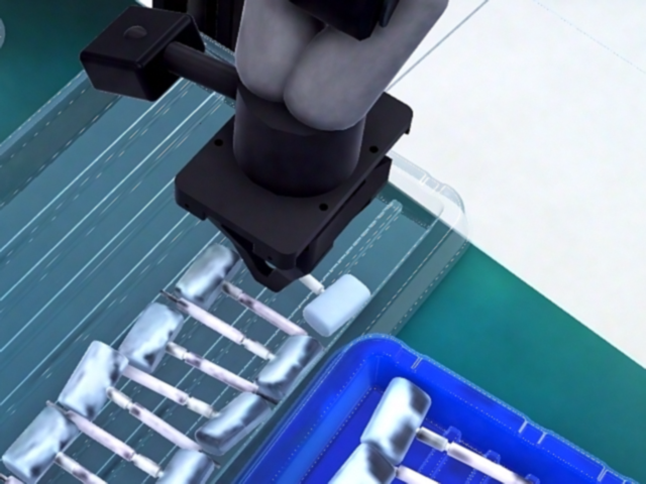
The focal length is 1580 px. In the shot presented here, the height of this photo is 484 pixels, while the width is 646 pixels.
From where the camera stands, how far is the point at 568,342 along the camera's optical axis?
79.7 cm

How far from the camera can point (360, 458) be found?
657 mm

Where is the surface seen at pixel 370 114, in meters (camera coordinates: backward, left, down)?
(-0.720, -0.022, -0.058)

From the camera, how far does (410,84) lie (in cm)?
185.4

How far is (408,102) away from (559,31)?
0.226m

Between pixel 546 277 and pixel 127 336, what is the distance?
1015 mm

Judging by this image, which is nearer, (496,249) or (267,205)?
(267,205)

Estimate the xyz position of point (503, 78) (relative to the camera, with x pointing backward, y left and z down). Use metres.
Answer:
(-1.871, -0.214, -0.194)

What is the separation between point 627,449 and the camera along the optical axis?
765mm

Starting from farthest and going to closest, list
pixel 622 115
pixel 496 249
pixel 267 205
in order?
pixel 622 115 > pixel 496 249 > pixel 267 205

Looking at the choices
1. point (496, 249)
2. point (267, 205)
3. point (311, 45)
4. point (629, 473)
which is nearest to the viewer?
point (311, 45)

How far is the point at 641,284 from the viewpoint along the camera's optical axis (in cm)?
172.2

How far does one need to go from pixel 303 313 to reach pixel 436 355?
0.229ft

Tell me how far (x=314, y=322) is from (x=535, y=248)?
3.243ft

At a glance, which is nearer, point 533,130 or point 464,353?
point 464,353

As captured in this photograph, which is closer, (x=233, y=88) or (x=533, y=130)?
(x=233, y=88)

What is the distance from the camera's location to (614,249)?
1746mm

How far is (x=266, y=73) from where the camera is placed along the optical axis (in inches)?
25.58

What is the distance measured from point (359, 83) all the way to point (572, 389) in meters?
0.226

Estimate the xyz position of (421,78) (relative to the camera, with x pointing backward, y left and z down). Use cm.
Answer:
(-186.1, -11.6, -19.3)

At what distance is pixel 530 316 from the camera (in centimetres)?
80.3

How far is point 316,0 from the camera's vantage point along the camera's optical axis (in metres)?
0.626

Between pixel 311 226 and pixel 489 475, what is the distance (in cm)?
13.1
